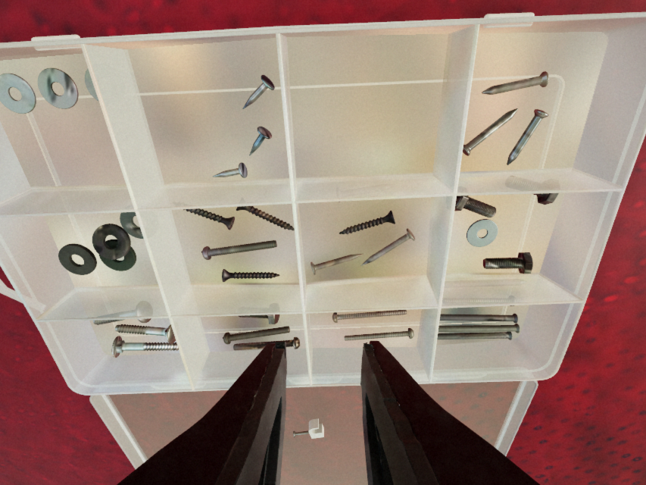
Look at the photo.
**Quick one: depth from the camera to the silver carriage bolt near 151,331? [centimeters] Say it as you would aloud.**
eighteen centimetres

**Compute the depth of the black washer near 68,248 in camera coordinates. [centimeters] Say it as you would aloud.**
sixteen centimetres

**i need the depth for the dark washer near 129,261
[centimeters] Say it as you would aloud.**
sixteen centimetres

